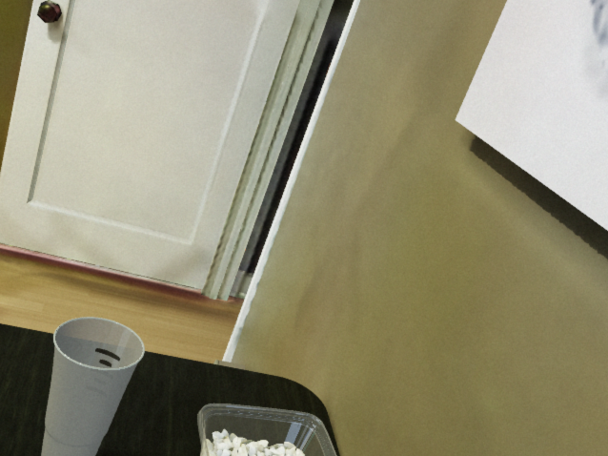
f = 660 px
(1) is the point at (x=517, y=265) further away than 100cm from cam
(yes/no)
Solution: No.
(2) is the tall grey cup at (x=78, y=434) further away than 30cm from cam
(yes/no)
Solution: Yes.
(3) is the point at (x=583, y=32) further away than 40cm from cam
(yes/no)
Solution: Yes.
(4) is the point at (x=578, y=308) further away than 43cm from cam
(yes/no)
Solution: Yes.
